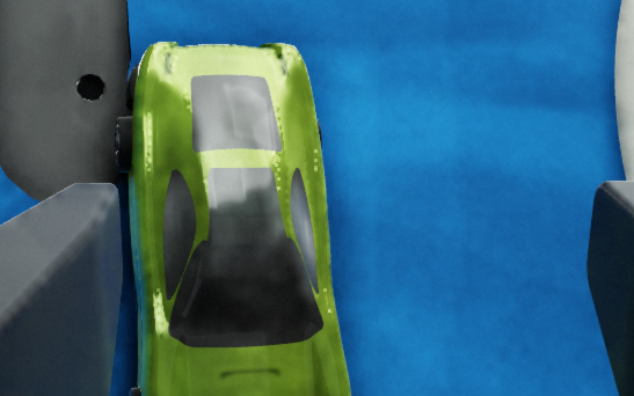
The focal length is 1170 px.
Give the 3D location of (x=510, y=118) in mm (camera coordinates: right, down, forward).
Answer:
(37, -15, 224)

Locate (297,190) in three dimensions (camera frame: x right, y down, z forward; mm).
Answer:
(-3, -1, 188)

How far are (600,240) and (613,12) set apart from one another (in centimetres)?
13.9

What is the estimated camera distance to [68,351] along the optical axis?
0.089 metres

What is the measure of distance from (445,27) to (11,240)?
149 mm

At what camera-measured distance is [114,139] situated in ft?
0.671

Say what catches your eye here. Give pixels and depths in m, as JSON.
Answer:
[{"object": "green toy car", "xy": [271, 349], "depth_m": 0.183}]

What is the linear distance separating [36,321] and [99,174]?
124mm

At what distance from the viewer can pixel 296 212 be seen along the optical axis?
0.186 meters

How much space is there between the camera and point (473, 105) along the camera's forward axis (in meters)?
0.222

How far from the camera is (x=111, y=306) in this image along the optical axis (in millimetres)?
104

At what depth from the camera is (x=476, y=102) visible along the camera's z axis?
0.731 ft

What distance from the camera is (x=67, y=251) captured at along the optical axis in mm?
88

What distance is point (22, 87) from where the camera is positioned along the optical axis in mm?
203

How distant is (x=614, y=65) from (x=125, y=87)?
0.097 metres
